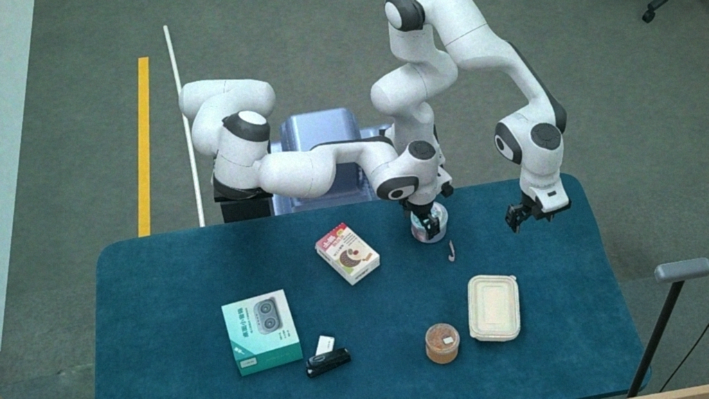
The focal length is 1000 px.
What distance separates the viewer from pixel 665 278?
1612 millimetres

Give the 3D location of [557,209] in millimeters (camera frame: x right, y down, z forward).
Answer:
(472, 23, 2327)

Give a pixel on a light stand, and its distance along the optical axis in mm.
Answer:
(686, 269), 1614 mm

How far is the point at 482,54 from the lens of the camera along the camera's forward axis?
2.276 metres

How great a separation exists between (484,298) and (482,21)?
727mm

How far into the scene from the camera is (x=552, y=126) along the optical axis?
7.342 feet

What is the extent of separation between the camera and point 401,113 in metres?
2.647

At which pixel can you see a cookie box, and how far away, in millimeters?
(345, 260), 2698 millimeters

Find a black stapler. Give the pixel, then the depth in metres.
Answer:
(324,363), 2.501 metres

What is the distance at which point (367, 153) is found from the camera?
2.538 meters

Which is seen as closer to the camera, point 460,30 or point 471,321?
point 460,30

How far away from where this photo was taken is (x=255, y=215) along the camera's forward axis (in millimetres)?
2943

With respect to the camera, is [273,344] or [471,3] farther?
[273,344]

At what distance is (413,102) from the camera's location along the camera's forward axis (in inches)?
103.45

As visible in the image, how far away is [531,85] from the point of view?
2329mm

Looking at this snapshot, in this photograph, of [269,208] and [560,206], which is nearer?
[560,206]

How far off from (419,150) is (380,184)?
5.04 inches

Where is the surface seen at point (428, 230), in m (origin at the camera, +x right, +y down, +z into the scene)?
(0.198, 0.083, 2.688)

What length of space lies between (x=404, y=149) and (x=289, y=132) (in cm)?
40.2

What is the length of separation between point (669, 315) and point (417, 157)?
89.8cm
